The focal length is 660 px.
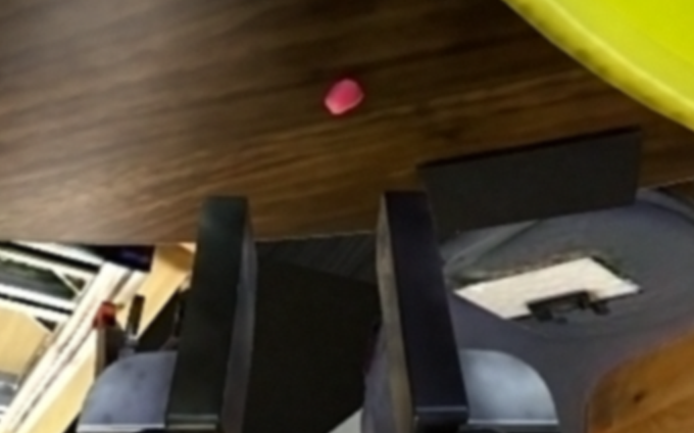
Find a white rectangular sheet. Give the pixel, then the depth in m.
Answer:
[589,287], 1.312 m

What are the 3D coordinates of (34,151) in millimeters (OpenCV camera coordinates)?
(-71, -15, 147)

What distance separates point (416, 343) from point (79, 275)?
1.625ft

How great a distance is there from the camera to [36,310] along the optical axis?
1.884ft

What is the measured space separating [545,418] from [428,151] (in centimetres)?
7.3

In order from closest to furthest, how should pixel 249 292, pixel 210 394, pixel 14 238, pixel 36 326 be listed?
1. pixel 210 394
2. pixel 249 292
3. pixel 14 238
4. pixel 36 326

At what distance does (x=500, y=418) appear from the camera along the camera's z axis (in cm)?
9.0

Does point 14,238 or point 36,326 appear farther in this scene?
point 36,326

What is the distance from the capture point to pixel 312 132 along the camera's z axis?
14.4 cm

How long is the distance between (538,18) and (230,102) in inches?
4.09

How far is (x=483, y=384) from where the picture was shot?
0.302ft

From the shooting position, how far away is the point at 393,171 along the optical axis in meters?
0.156

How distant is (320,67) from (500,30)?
0.118 feet

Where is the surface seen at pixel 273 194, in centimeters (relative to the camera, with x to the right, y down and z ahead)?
(-1.8, -0.6, 16.2)

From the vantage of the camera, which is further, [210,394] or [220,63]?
[220,63]

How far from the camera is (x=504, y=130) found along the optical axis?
145mm

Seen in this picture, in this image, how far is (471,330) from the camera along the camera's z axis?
1504 millimetres

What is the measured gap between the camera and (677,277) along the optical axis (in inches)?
51.97
